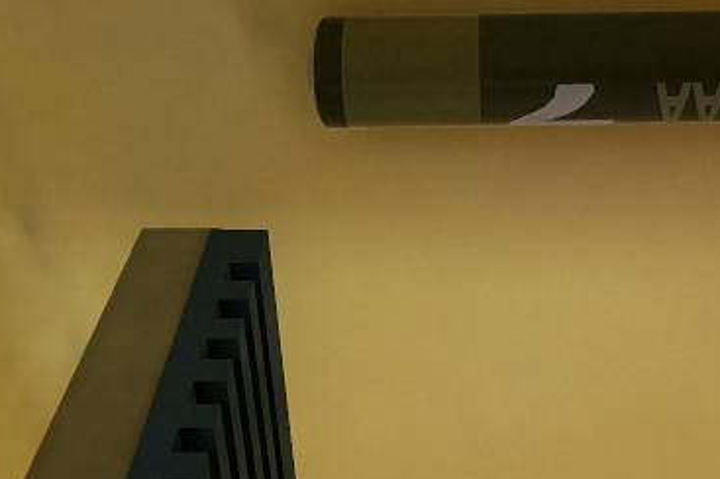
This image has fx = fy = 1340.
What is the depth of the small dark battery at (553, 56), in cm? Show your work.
Actual span ≈ 1.0 cm
Opposite edges: (553, 11), (555, 125)
Span in pixels = sqrt((555 - 553)^2 + (125 - 11)^2) = 114 px
Distance from the camera = focal length * actual span / span in pixels = 1340 * 1.0 / 114 = 11.8 cm
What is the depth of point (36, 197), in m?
0.135
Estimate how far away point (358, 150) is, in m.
0.134
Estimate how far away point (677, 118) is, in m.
0.121
